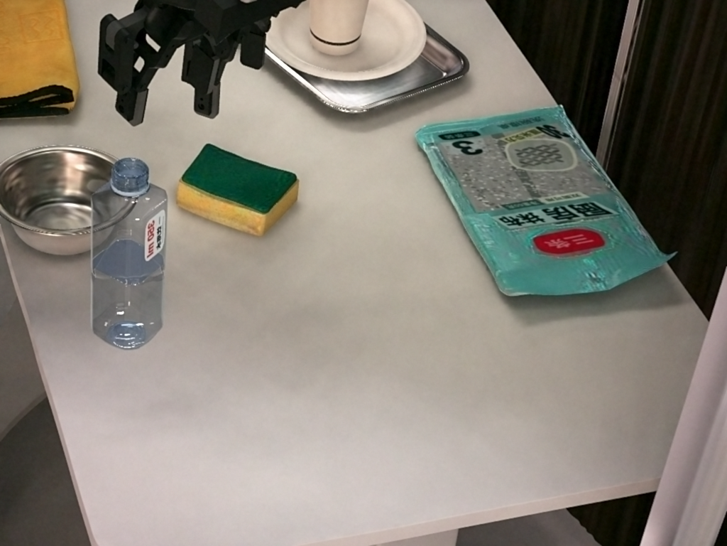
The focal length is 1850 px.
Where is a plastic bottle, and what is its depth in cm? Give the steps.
Location: (127, 221)
Edges: (90, 254), (165, 254)
Size in the image = 165 - 90 = 75 px
True size ≈ 6.2 cm
Distance from the camera = focal length · true size / size in the image = 1850 · 6.2 / 75 = 152.9 cm
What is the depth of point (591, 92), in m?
2.177
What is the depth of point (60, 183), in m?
1.735
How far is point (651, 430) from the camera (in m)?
1.581
